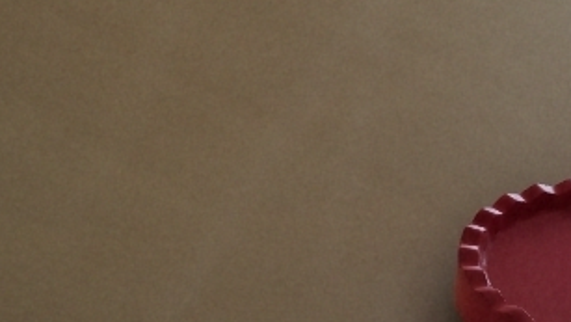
**What's the camera's distance to the point at [426, 95]?**
353 millimetres

**Straight-line distance, the point at [365, 228] to the point at [222, 166]?**
21 millimetres

**Now find how far the point at [58, 213] is from the point at [90, 10].**
45 millimetres

**Any idea how far the point at [426, 95] is from the point at [499, 45]?**
14 millimetres

